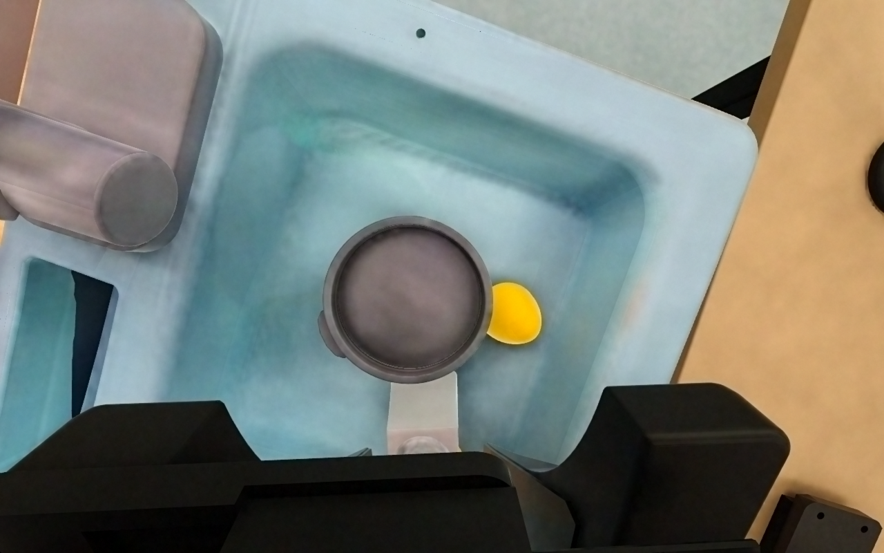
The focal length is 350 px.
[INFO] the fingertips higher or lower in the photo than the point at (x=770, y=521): higher
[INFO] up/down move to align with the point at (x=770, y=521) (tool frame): 7.1 inches down
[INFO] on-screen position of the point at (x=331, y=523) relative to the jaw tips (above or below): below
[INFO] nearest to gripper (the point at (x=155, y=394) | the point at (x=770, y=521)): the point at (x=155, y=394)
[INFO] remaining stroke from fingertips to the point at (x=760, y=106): 7.4 inches
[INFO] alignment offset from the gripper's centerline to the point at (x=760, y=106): 10.6 inches right; 5.8 inches up
